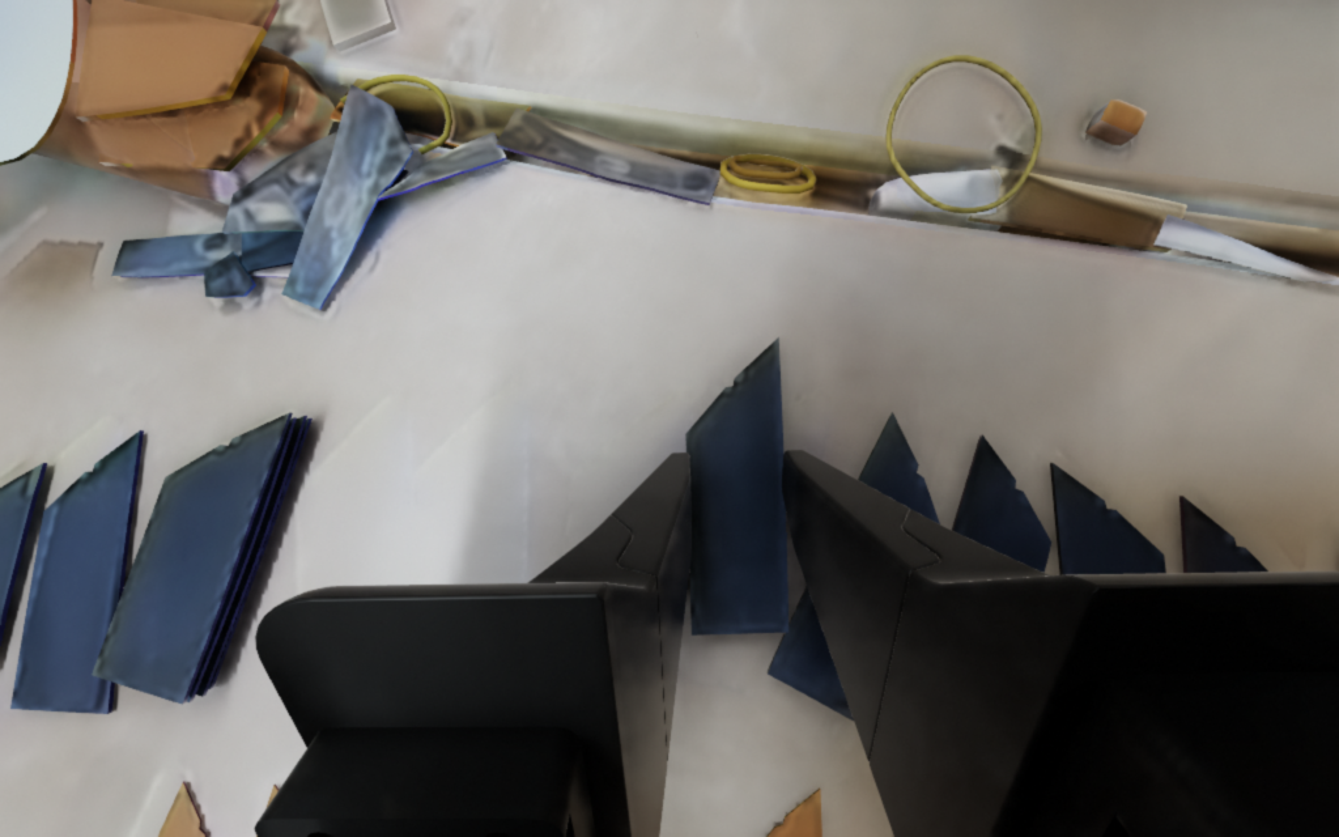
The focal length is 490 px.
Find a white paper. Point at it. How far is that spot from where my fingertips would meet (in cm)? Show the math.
Where the fingertips would meet: pixel (733, 473), depth ≈ 11.2 cm
White paper: pixel (1182, 234), depth ≈ 11.7 cm
Forward = object depth − fingertip depth = 11.7 − 11.2 = 0.5 cm
Right of the fingertips ≈ 10.9 cm
Down from the fingertips ≈ -5.7 cm
Straight-line distance = √(forward² + right² + down²) = √(0.5² + 10.9² + (-5.7)²) = 12.3 cm
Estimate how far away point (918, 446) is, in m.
0.116
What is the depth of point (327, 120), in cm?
12.6
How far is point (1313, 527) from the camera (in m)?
0.112
